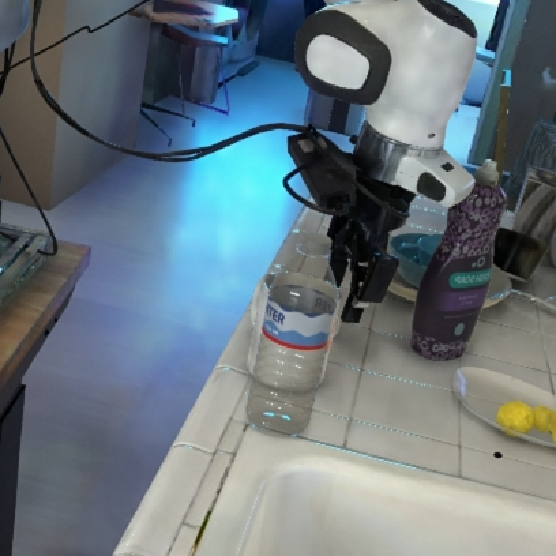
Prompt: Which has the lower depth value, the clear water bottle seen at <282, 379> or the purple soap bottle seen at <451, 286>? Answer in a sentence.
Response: Pretty sure it's the clear water bottle.

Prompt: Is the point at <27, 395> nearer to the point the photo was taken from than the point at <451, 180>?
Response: No.

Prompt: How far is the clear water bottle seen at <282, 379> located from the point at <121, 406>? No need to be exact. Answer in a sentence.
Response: I'd say 180 centimeters.

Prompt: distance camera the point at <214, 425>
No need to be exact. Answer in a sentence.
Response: The camera is 86 centimeters from the point at <214, 425>.

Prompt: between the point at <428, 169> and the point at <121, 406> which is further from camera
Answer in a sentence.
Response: The point at <121, 406>, it's more distant.

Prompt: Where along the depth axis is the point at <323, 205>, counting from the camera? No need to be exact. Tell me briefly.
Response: 90 centimeters.

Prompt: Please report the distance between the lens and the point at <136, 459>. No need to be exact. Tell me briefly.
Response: 234 centimeters or so.

